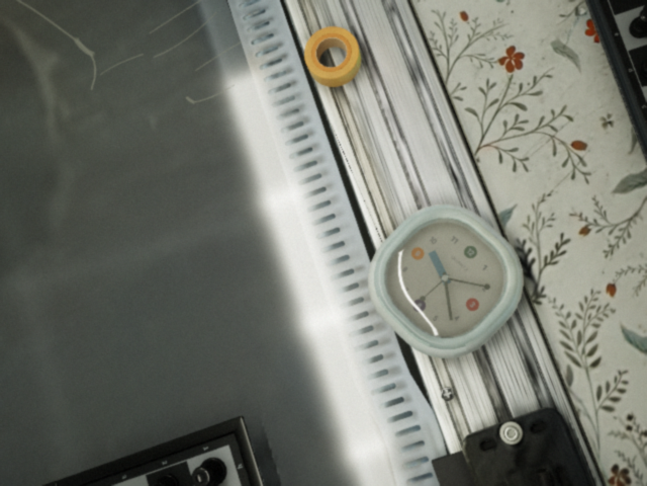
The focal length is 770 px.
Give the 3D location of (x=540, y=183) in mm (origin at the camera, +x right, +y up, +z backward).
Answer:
(155, 42, -548)

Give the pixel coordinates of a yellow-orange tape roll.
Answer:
(331, 32)

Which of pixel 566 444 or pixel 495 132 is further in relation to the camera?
pixel 495 132

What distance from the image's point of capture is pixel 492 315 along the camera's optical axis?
1.634 ft

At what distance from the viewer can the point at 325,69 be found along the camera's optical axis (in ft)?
1.86

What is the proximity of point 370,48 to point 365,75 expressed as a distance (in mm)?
22

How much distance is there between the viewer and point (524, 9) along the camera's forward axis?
1.866 ft

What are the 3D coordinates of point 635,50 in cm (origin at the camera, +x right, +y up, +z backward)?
(21.5, 13.3, -53.0)

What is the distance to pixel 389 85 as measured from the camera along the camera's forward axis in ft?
1.90

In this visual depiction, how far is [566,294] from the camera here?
1.752 feet

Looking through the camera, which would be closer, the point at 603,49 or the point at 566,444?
the point at 566,444

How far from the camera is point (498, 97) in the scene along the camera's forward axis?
1.845 ft

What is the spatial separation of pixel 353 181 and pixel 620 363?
225mm

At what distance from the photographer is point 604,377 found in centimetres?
52.2

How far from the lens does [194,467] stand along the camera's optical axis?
1.773 feet

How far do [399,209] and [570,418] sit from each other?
187 mm

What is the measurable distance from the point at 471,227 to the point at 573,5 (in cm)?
19.1

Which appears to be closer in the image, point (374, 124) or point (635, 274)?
point (635, 274)
